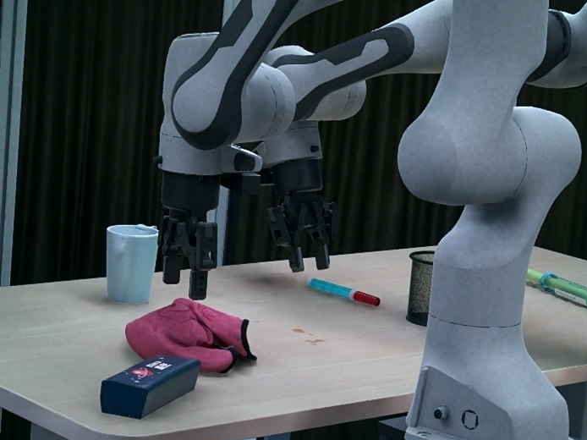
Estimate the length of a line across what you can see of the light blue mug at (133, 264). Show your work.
Physical span ≈ 7.1 cm
Opposite edges: (106, 264), (155, 264)
Span in the image = 155 - 106 = 49 px
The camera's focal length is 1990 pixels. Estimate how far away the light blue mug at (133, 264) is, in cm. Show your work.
Depth = focal length · physical span / span in the image = 1990 · 7.1 / 49 = 288.3 cm
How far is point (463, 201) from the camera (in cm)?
225.2
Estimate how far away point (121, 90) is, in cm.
344.2
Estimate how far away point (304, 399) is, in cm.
247.1
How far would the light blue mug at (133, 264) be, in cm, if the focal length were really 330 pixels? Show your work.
Depth = focal length · physical span / span in the image = 330 · 7.1 / 49 = 47.8 cm
